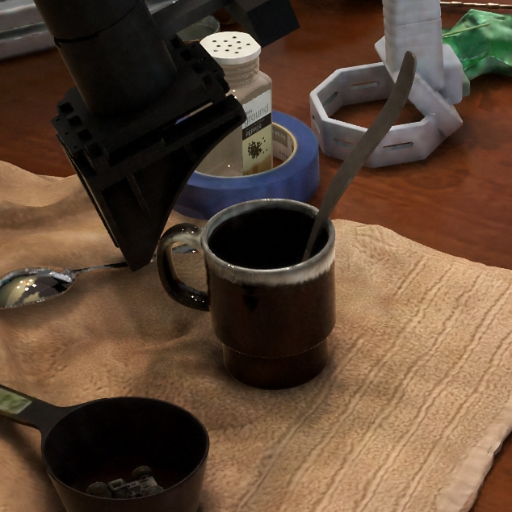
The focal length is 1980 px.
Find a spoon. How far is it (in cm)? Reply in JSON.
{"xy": [28, 284], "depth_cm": 118.5}
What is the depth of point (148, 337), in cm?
116.3
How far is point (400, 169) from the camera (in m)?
1.30
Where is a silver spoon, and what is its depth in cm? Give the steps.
Position in the image: (397, 95)
Opposite edges: (303, 255), (416, 59)
Size in the image = √((416 − 303)² + (255 − 59)²) = 226 px
Physical size ≈ 12.9 cm
Distance = focal length × physical size ÷ size in the image = 1980 × 12.9 ÷ 226 = 113.0 cm
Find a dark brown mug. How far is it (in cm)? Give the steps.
Position in the image: (267, 287)
Opposite edges: (245, 201), (247, 385)
Size in the image = √((247 − 245)² + (385 − 201)²) = 184 px
Physical size ≈ 10.4 cm
Distance = focal length × physical size ÷ size in the image = 1980 × 10.4 ÷ 184 = 111.9 cm
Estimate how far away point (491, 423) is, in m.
1.08
